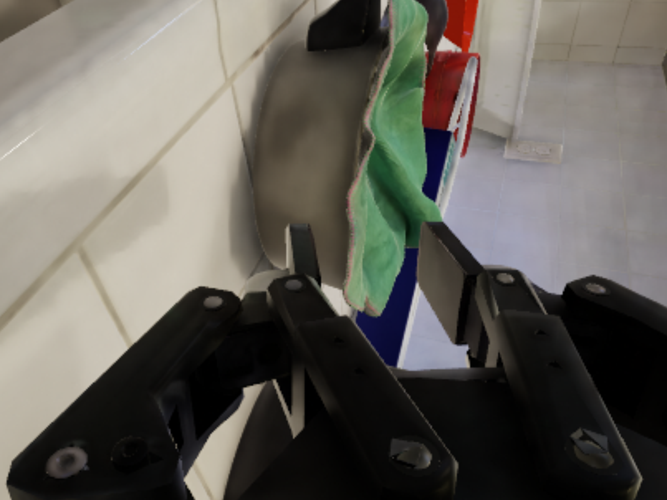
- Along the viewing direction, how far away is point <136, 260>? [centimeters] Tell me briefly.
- The depth of point <136, 260> is 19.6 centimetres.
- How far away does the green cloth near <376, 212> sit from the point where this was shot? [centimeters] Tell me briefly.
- From the viewpoint of this photo, the green cloth near <376, 212> is 32.8 centimetres away.
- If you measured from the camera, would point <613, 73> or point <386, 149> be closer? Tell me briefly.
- Weighing point <613, 73> against point <386, 149> for camera distance, the nearer is point <386, 149>.
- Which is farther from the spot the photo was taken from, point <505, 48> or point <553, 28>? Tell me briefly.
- Comparing point <505, 48> with point <553, 28>, the object at greater depth is point <553, 28>.
